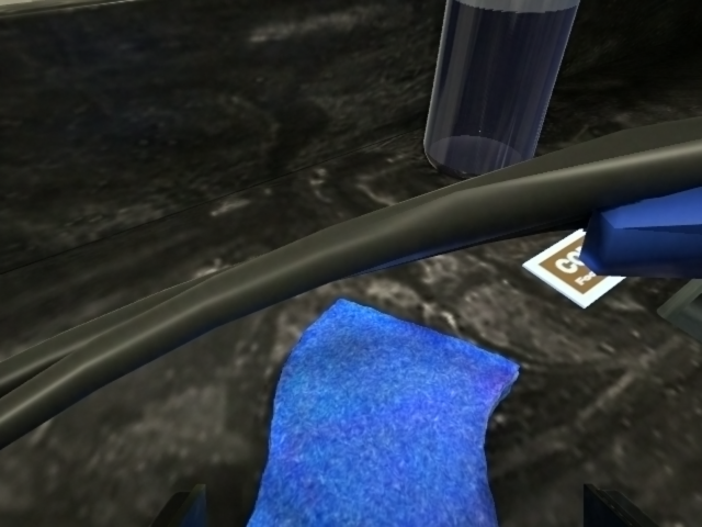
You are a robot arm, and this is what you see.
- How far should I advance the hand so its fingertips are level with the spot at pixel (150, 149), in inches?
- I'd say 3.8 in.
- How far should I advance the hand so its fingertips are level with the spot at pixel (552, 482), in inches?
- I'd say 0.9 in.
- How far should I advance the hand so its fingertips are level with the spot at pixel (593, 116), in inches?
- I'd say 8.6 in.
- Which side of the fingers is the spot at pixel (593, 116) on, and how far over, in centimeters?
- Best guess: 17.7 cm right.
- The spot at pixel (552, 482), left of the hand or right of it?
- Right, as far as I can tell.
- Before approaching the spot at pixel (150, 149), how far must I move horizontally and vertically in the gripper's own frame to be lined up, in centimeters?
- Aligning the claw with the spot at pixel (150, 149) in the gripper's frame takes 10.7 cm left and 11.4 cm up.
